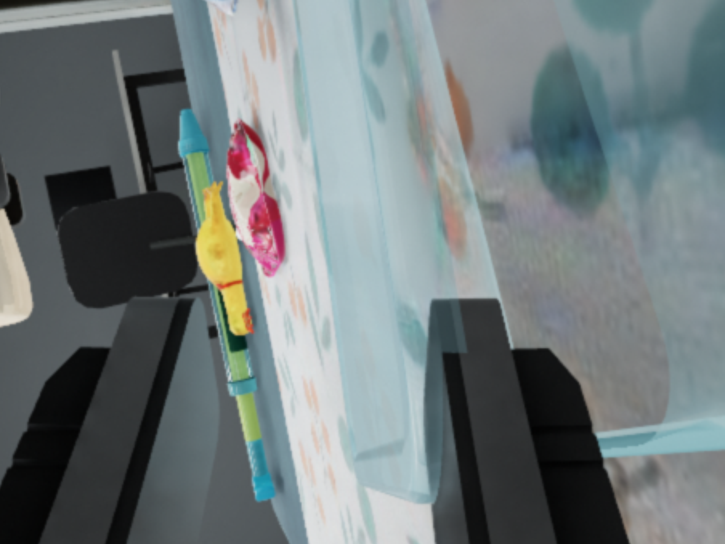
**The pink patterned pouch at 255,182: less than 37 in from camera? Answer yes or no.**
yes

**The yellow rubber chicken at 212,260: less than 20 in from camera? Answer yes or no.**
no

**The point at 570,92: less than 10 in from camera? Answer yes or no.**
yes

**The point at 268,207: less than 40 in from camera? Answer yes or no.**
yes

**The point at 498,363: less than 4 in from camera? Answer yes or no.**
yes

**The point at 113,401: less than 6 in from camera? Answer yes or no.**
yes

